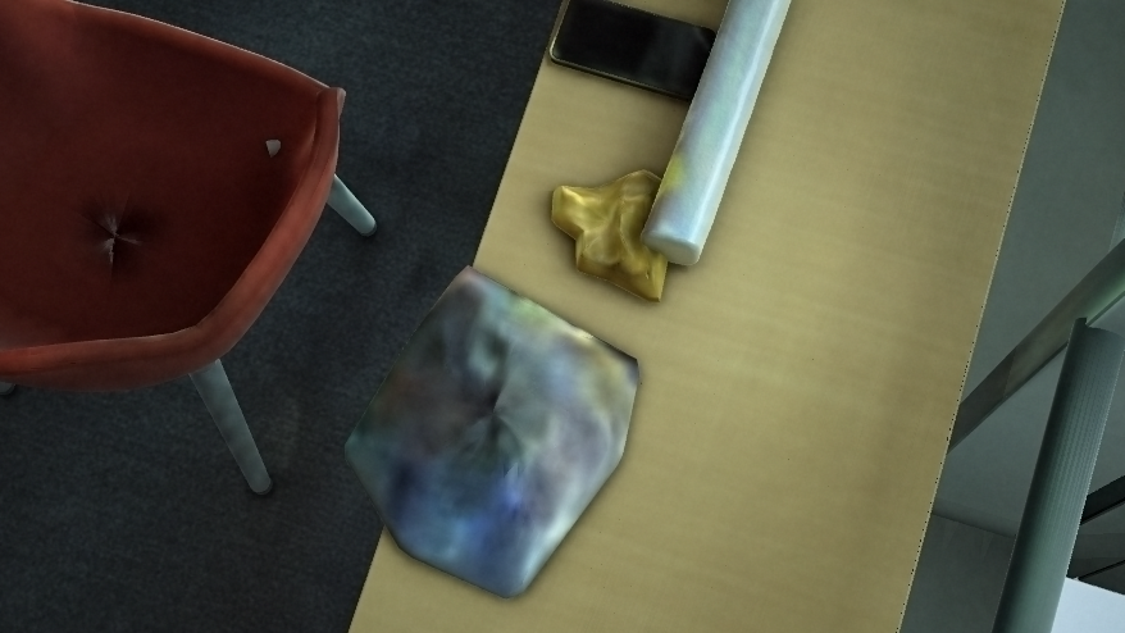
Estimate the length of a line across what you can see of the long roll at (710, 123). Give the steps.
True size ~ 5.5 cm
Opposite edges: (686, 114), (742, 136)
Size in pixels = sqrt((742 - 686)**2 + (136 - 114)**2) = 60 px
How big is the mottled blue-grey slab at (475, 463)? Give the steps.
True size ~ 25.5 cm
Opposite edges: (417, 559), (563, 319)
Size in pixels = sqrt((563 - 417)**2 + (559 - 319)**2) = 281 px
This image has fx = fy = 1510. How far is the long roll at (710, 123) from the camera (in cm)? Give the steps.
Distance = focal length * true size / size in pixels = 1510 * 5.5 / 60 = 138.4 cm
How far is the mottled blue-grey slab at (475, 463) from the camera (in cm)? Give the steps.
Distance = focal length * true size / size in pixels = 1510 * 25.5 / 281 = 137.0 cm
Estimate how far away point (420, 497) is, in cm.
135.1
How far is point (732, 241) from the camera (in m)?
1.399
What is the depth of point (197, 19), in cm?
229.3
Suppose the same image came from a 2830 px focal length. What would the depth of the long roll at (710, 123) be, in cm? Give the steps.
Distance = focal length * true size / size in pixels = 2830 * 5.5 / 60 = 259.4 cm
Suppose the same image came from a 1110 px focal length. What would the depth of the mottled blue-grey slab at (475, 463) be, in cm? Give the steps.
Distance = focal length * true size / size in pixels = 1110 * 25.5 / 281 = 100.7 cm
